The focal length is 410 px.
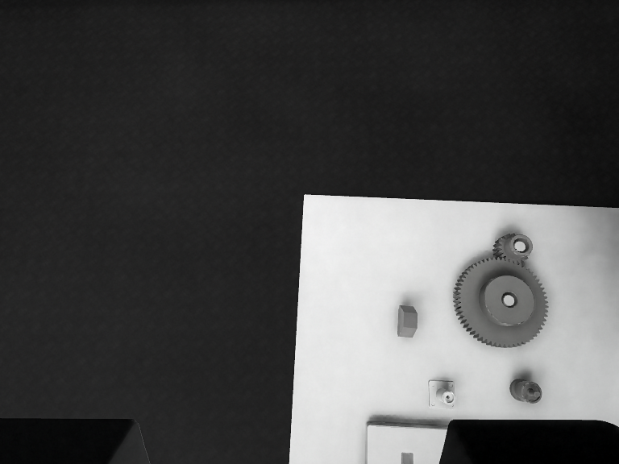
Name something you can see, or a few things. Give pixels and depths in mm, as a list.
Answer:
- small gray gear (505, 246): 294 mm
- large gray gear (488, 323): 285 mm
- gray angular block (403, 325): 270 mm
- small gray connector (524, 395): 270 mm

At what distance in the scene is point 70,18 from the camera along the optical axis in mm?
371

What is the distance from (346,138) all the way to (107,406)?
267 mm

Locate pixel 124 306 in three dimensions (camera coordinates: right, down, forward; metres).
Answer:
(-0.137, 0.055, 0.306)

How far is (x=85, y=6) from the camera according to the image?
1.226 ft

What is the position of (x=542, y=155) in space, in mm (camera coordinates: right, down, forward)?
(188, -62, 334)

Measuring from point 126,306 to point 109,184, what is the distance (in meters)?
0.099

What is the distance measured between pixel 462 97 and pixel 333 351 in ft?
0.765

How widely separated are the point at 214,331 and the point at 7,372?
149mm

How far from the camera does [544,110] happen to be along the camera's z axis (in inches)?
13.54

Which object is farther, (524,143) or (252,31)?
(252,31)

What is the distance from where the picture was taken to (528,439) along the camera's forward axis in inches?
1.70

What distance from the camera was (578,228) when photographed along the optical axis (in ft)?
1.023

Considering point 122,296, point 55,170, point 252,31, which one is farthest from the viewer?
point 252,31

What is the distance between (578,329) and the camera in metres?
0.293

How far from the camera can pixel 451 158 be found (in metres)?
0.334

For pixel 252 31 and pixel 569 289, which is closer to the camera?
pixel 569 289

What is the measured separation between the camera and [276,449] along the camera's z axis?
11.02 inches
